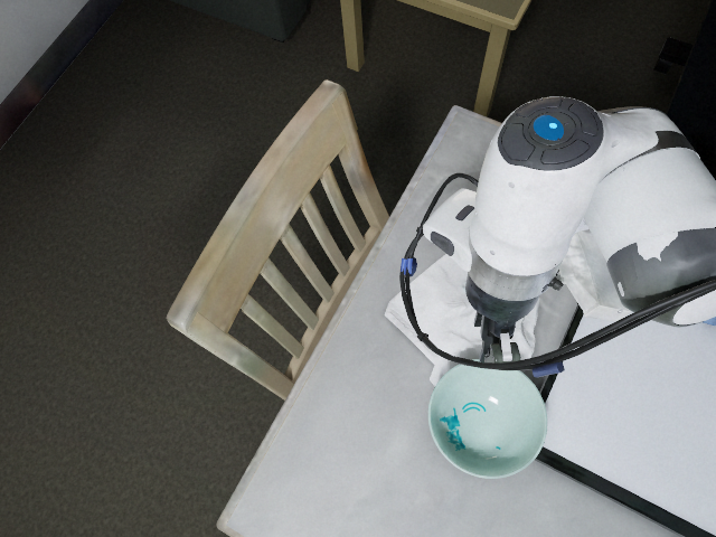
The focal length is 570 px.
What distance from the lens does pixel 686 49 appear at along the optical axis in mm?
1799

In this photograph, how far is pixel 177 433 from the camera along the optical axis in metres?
1.56

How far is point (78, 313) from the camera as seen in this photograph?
1707 millimetres

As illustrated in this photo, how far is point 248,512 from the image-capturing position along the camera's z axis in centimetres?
77.3

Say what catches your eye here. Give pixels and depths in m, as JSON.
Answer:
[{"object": "chair", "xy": [214, 272], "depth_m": 0.757}, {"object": "green bowl", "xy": [508, 434], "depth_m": 0.778}]

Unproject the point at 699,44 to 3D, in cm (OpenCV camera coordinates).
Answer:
(62.2, -40.8, 103.9)

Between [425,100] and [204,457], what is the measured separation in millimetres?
1303

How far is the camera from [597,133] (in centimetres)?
39.6

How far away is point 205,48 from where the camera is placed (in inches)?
80.69

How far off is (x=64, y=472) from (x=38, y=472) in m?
0.07

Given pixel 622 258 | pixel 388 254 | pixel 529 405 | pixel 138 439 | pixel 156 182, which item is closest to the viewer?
pixel 622 258

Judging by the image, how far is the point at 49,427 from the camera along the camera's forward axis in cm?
158.9

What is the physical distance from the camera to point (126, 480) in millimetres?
1525

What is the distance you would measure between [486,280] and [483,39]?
1.71 meters

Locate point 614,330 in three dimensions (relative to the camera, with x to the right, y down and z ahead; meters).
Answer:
(0.183, 0.044, 0.408)

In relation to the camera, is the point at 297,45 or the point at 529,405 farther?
the point at 297,45

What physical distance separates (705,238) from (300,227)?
144.8 cm

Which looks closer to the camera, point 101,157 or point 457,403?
point 457,403
